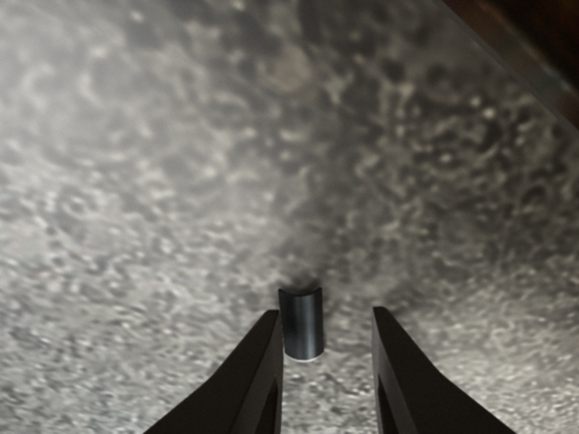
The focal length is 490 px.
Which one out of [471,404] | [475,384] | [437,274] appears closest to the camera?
[471,404]

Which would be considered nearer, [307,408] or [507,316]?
[507,316]

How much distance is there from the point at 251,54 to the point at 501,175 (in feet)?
0.172

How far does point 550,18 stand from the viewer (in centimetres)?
10.5

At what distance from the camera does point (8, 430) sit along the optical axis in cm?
15.5

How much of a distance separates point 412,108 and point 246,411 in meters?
0.057

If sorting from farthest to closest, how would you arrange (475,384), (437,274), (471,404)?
1. (475,384)
2. (437,274)
3. (471,404)

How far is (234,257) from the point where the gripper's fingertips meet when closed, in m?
0.028

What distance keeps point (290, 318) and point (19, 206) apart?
61 millimetres

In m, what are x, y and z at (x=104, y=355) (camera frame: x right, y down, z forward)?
(-0.048, 0.036, 0.131)

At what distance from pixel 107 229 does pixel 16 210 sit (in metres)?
0.018

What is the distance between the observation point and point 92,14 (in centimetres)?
7.8

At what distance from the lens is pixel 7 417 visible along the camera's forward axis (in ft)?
0.493

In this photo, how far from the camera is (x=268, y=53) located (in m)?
0.081

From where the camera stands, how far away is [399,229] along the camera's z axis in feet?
0.337

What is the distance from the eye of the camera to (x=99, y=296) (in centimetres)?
11.7

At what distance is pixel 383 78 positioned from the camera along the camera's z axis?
8.3 centimetres

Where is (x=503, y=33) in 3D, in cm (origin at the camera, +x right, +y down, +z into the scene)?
(4.8, -4.1, 10.7)

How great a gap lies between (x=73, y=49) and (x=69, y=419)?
11.5 centimetres

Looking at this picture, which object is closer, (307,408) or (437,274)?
(437,274)

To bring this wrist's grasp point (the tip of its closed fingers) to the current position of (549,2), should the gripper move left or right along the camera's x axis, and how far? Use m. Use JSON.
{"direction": "right", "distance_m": 0.047}

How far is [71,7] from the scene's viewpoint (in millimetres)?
78

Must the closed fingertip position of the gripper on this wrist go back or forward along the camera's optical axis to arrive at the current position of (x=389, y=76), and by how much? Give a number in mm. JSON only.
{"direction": "back", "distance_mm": 34}

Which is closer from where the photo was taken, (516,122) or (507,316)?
(516,122)

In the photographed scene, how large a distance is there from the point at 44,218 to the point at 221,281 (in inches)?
1.51

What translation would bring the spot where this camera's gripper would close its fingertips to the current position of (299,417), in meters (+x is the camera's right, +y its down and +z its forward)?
(-0.006, 0.034, 0.032)

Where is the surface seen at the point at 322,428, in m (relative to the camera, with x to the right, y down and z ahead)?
(0.010, 0.065, 0.152)
